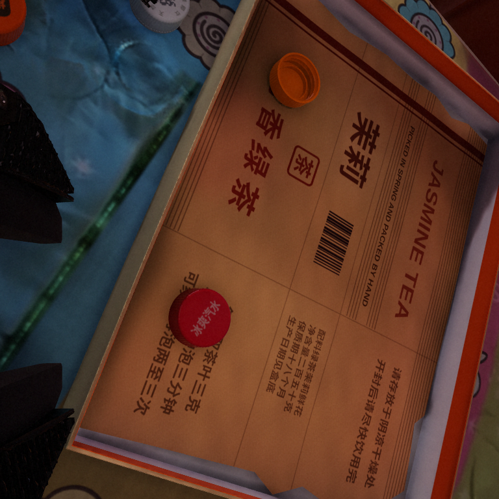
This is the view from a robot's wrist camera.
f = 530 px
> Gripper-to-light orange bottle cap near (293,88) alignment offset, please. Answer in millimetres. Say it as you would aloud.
eighty-four millimetres right and one hundred twenty-nine millimetres up
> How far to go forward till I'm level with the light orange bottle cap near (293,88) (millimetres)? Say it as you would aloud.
one hundred thirty-three millimetres
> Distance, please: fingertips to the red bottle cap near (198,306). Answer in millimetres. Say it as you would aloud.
eighty-seven millimetres
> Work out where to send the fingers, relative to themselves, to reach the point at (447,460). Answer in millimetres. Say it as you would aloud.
one hundred seventy-seven millimetres right, one hundred millimetres down and one hundred sixty-three millimetres forward
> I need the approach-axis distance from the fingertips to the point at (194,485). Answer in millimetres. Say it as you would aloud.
fifty-six millimetres
